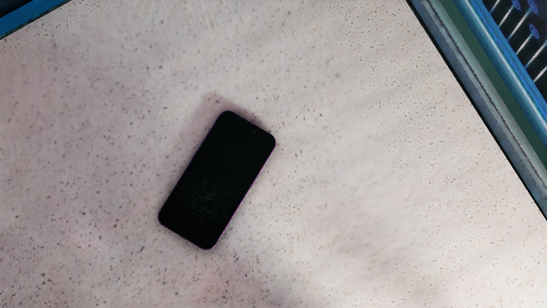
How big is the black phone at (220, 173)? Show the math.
Real span ≈ 14.7 cm
Edges: (181, 237), (252, 122)
Span in pixels = √((252 - 181)² + (237 - 122)²) = 135 px
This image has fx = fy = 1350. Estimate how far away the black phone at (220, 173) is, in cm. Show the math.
Depth = focal length · real span / span in pixels = 1350 · 14.7 / 135 = 147.0 cm
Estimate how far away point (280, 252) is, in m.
1.463
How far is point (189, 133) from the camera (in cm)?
148.5
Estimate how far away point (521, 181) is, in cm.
148.5
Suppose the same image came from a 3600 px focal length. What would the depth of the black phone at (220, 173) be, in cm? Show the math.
Depth = focal length · real span / span in pixels = 3600 · 14.7 / 135 = 392.0 cm
